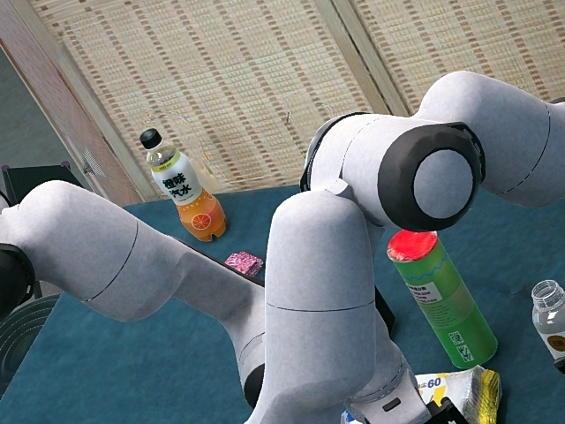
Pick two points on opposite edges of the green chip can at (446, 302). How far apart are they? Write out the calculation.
True size: about 6.5 cm
Endpoints: (424, 315), (468, 291)
Apparent size = sqrt((468 - 424)^2 + (315 - 291)^2) = 50 px
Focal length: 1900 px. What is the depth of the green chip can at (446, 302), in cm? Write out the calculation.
Distance from the camera = focal length * true size / apparent size = 1900 * 6.5 / 50 = 247.0 cm
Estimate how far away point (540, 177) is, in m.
1.938
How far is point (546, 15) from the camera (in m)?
2.803
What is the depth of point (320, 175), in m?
1.915
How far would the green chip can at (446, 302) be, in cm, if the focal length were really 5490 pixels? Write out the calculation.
Distance from the camera = focal length * true size / apparent size = 5490 * 6.5 / 50 = 713.7 cm
